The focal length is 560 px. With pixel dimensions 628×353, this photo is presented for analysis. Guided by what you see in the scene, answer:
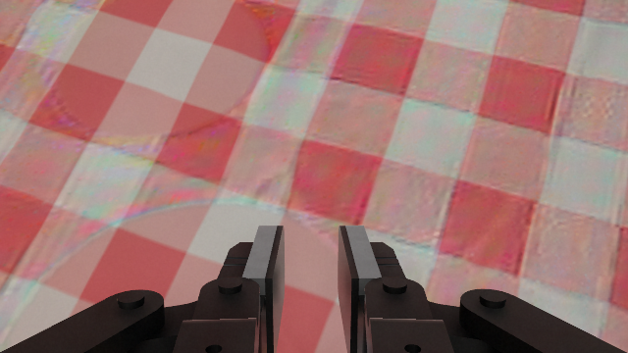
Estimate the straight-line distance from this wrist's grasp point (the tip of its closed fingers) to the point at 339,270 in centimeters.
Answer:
0.9

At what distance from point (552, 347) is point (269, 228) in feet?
0.26

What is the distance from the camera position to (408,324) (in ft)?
0.30

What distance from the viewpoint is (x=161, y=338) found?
106 millimetres

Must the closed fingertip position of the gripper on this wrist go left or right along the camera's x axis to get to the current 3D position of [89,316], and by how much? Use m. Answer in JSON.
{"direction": "left", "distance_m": 0.041}

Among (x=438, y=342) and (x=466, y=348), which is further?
(x=466, y=348)

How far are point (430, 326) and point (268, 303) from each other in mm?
43

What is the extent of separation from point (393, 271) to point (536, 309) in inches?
1.44

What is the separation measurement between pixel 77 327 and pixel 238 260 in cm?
4.7

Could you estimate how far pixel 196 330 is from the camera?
0.09 metres

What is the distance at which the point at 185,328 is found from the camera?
0.294 feet

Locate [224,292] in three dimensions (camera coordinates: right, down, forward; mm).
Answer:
(-18, 23, 112)

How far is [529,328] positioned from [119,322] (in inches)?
2.88

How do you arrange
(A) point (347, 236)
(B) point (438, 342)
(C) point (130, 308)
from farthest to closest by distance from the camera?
(A) point (347, 236)
(C) point (130, 308)
(B) point (438, 342)

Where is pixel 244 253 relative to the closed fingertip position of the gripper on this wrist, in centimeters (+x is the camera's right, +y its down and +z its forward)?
(-1.7, -0.5, -0.8)

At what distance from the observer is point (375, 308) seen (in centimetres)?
10.7

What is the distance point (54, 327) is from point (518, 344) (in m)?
0.08

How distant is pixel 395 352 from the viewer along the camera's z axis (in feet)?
0.27

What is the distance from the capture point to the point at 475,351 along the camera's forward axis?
0.11m

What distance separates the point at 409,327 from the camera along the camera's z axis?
90 mm

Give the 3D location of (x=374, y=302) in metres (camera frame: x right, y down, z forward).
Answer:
(0.012, 0.024, 0.109)

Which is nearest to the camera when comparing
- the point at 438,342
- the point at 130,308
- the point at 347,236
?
the point at 438,342

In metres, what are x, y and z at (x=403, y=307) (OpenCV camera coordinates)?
(0.017, 0.025, 0.107)

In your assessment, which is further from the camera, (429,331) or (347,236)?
(347,236)

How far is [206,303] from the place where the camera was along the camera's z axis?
108 millimetres

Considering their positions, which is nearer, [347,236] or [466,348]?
[466,348]
